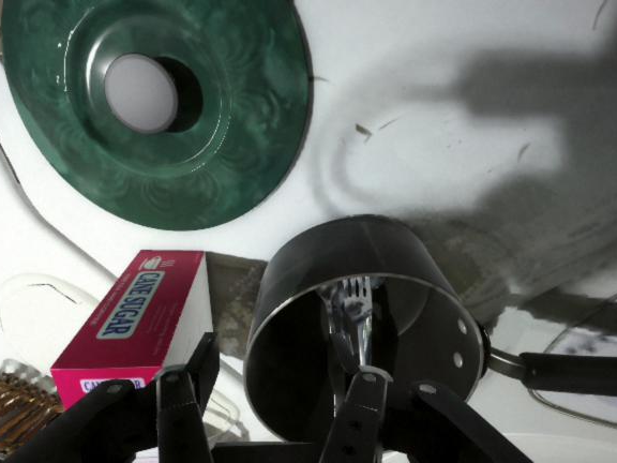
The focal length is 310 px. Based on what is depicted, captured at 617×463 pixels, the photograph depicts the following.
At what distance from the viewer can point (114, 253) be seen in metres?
0.300

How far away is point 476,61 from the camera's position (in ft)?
0.837

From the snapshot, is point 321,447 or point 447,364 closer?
point 321,447

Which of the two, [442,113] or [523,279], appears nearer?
[442,113]

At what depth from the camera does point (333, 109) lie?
26.0 cm

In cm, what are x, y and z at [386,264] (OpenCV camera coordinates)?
(5.3, 2.3, 22.5)

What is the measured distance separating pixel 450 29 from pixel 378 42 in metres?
0.053

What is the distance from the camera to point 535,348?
345 mm

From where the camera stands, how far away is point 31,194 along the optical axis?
273mm

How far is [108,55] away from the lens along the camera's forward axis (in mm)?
212

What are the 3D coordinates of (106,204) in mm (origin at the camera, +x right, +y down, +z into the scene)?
(-189, -25, 268)

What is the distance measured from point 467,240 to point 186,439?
1.038 ft

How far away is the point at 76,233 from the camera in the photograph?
28.7 centimetres

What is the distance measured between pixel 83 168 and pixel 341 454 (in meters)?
0.286

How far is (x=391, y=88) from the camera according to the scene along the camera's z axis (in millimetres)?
257

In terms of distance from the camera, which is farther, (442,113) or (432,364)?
(432,364)

